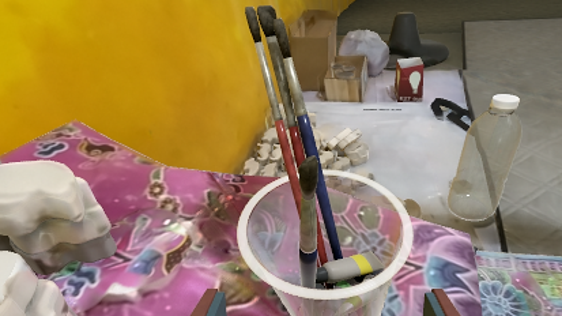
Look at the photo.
How much jaw opening does the clear plastic bottle at <501, 143> require?
Close to 83 millimetres.
What depth would a depth sensor at the camera report for the clear plastic bottle at <501, 143>?
I'd say 600 millimetres.
The small open box at <340, 74> is how far from the camera?
Its depth is about 1237 millimetres.
Please determine how far apart the clear plastic bottle at <501, 143> and the small open box at <340, 74> are.
~732 millimetres
Compute the real length of the clear plastic bottle at <501, 143>.
close to 207 millimetres
